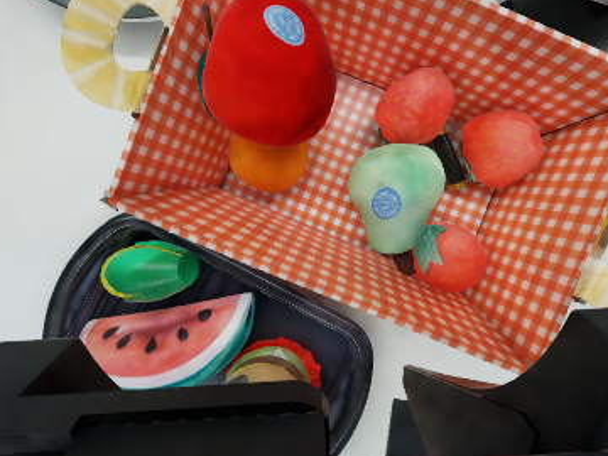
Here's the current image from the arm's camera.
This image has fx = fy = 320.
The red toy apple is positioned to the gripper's left.
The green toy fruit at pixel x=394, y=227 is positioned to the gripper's right.
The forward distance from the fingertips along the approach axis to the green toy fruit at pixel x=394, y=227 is 88mm.
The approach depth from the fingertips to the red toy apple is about 55mm.
